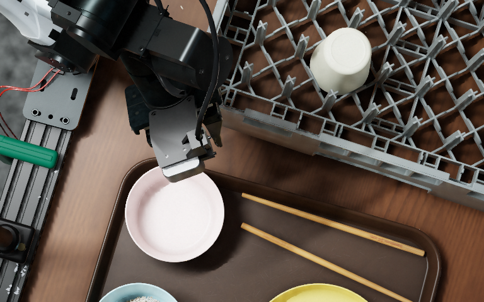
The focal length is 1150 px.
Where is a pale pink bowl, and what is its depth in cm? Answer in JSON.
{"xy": [152, 213], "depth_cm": 142.0}
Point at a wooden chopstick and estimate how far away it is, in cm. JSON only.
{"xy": [343, 226], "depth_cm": 142.2}
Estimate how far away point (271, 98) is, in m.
1.455
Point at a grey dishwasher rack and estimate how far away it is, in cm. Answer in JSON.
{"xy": [268, 132], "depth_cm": 139.6}
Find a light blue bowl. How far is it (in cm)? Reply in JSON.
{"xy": [162, 296], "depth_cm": 138.3}
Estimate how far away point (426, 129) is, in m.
1.456
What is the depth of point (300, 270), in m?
1.419
